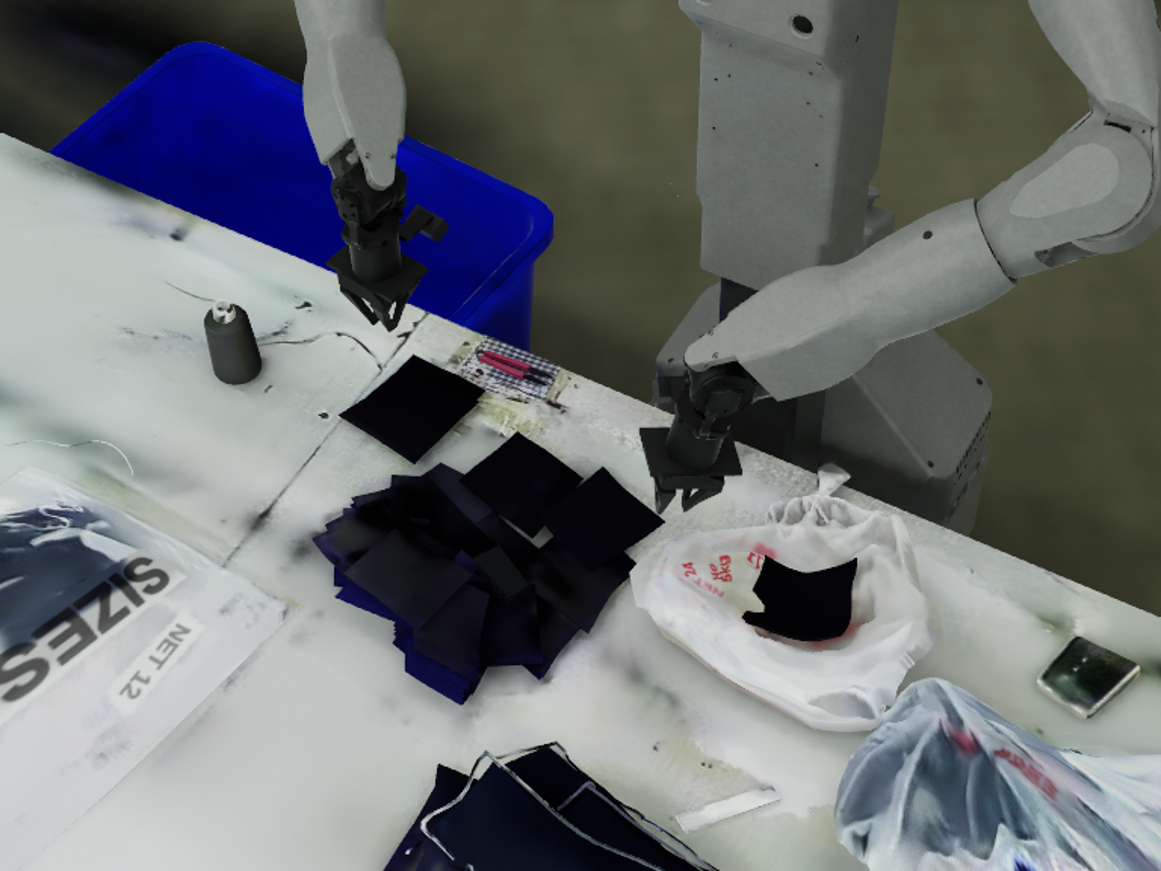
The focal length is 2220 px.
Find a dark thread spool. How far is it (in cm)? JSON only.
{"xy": [241, 362], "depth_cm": 276.7}
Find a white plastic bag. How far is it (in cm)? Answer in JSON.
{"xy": [839, 697], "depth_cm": 239.1}
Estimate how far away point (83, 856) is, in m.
2.367
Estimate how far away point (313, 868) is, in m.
2.353
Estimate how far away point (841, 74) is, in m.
2.496
